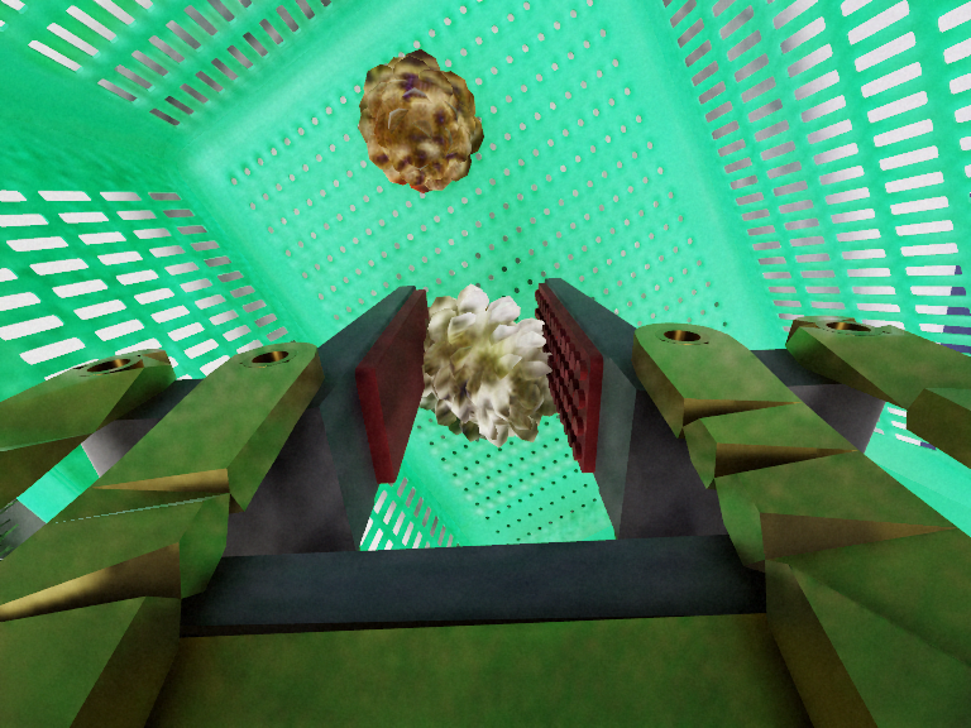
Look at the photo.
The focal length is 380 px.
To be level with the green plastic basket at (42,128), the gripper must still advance 4 centimetres.
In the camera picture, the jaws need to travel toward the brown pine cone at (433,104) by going up.
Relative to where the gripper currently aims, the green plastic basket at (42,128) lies 14 centimetres left and 5 centimetres up.
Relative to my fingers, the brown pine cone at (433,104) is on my left.
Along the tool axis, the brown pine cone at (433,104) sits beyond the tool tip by 6 centimetres.
